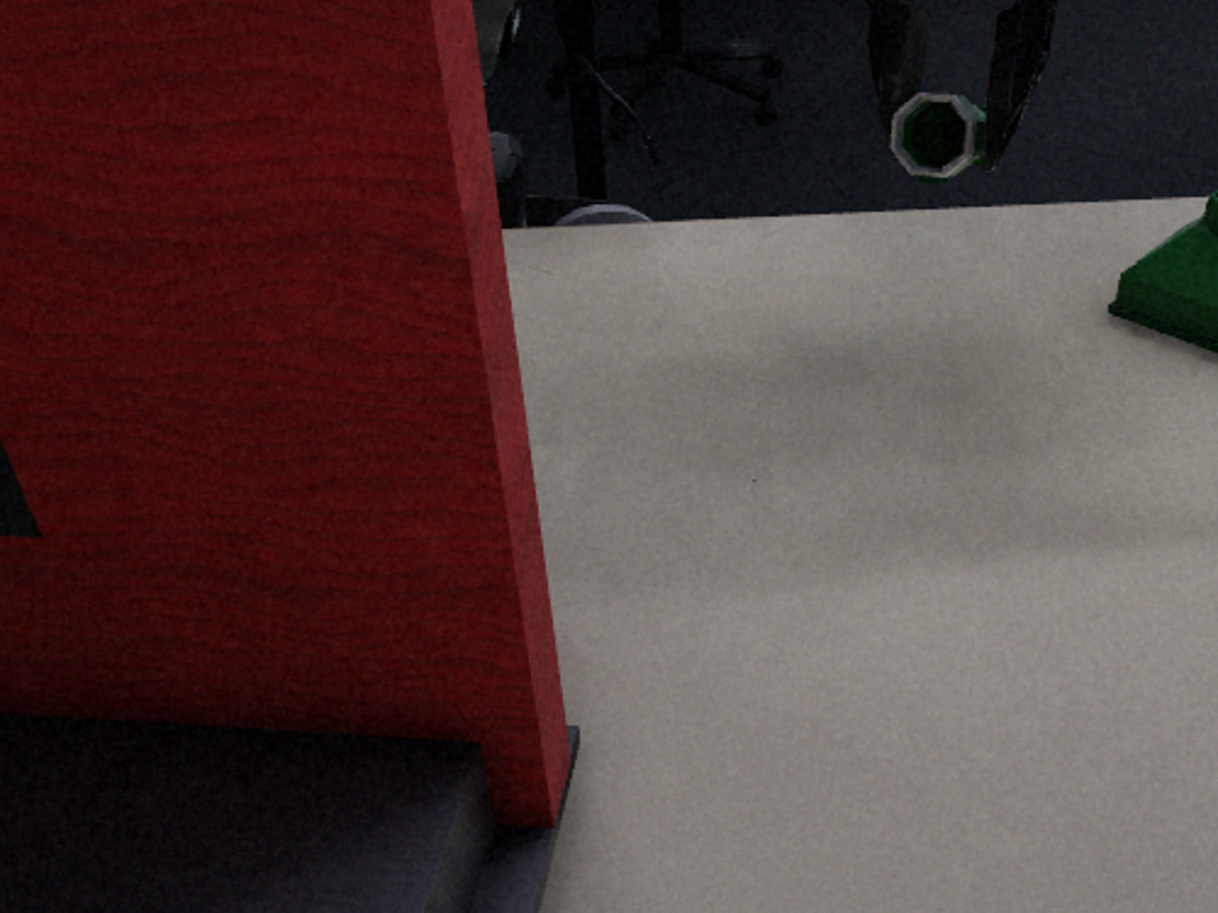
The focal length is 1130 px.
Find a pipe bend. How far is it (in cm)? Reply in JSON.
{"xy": [926, 118], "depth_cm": 40.7}
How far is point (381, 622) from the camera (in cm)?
23.8
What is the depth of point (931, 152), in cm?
41.4
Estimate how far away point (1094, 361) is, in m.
0.454
